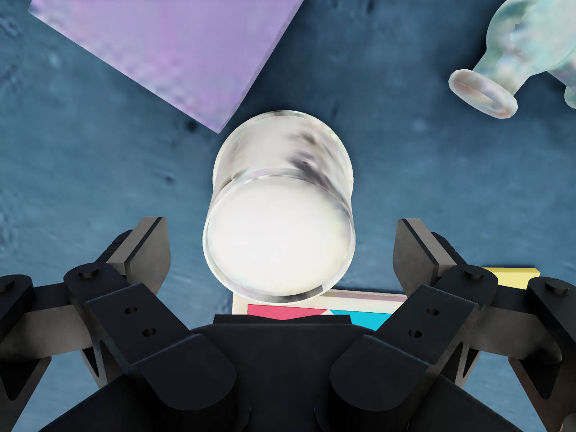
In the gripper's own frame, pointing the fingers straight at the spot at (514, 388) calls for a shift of 16.7 cm right and 16.0 cm down.
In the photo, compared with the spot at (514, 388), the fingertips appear higher.
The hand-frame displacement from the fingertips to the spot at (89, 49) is 6.5 cm left, 6.7 cm up and 0.6 cm forward.
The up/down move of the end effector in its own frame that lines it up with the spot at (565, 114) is 3.5 cm up.
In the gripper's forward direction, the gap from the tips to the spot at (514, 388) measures 7.6 cm.
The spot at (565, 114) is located 17.3 cm from the end effector's fingertips.
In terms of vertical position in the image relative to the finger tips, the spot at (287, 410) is further down.
